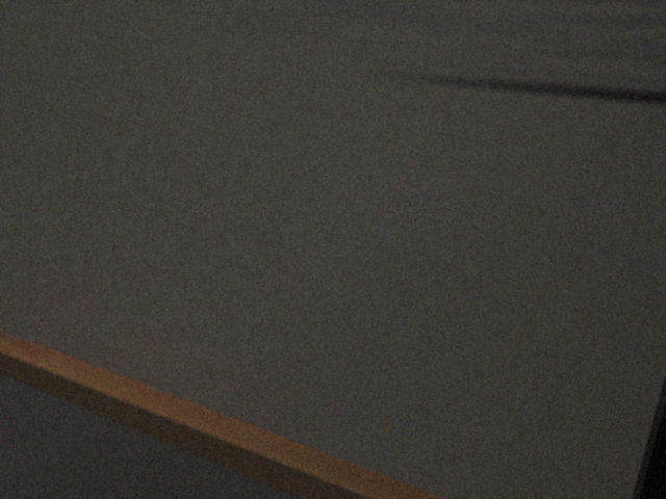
> Where along the depth axis is the spot at pixel column 178, row 493, counting from the camera?
about 0.223 m
> Compute the depth of the spot at pixel column 168, row 494 in camera coordinates.
about 0.226 m
> the depth at the spot at pixel column 198, row 460?
about 0.211 m
> In this picture, how far from the camera is the spot at pixel column 84, row 464?
about 0.246 m
> For this image, determine the depth of the spot at pixel column 103, row 450.
about 0.236 m
> Which one's nearer, the spot at pixel column 120, row 498 or the spot at pixel column 279, row 492?
the spot at pixel column 279, row 492
